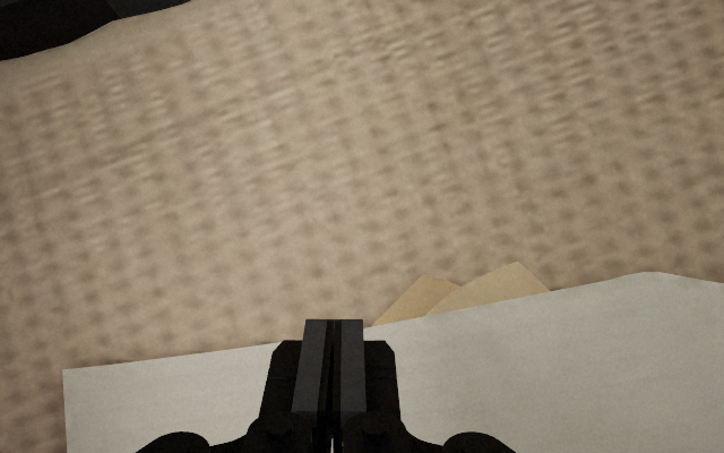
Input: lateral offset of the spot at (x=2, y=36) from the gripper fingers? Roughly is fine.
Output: Left: 6 inches.
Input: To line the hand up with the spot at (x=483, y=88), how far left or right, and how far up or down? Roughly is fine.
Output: Right: 2 inches / up: 1 inch.
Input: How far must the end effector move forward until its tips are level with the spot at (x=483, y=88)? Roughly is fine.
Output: Approximately 5 inches.
